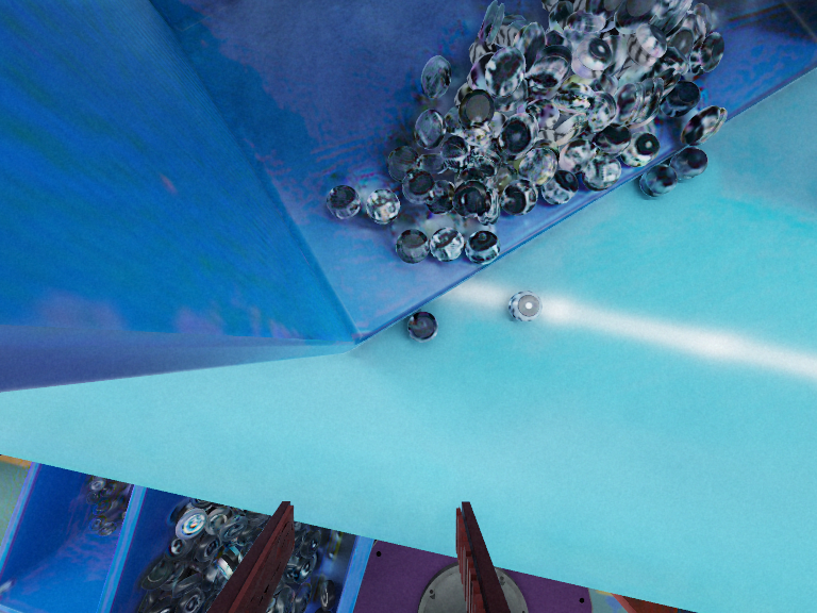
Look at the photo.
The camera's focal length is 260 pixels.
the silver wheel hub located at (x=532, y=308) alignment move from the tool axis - 0.104m right, 0.097m up
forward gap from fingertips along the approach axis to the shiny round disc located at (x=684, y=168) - 0.084m
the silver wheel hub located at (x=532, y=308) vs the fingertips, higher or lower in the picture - higher
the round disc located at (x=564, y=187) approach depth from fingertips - 0.064m
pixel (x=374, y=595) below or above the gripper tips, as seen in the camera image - below
